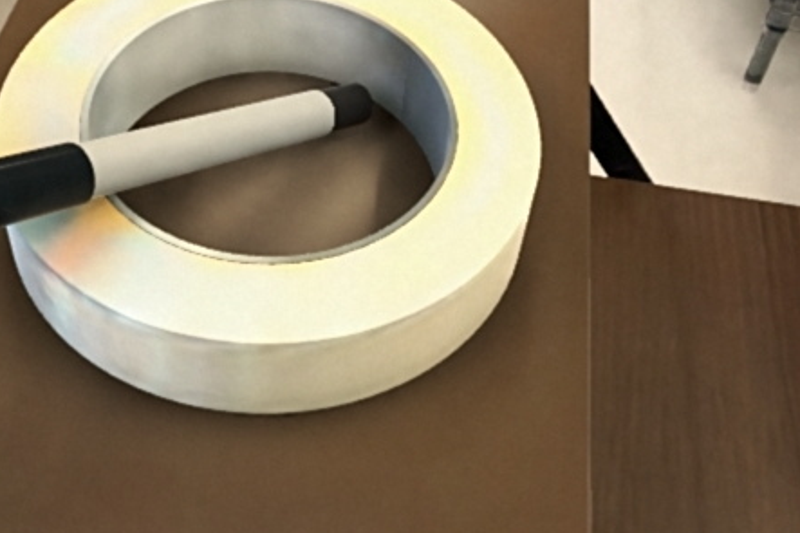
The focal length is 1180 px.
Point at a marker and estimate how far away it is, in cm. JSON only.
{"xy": [232, 143], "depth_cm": 23.9}
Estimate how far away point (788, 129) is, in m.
1.53
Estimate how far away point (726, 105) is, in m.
1.55
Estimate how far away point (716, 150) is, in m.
1.49
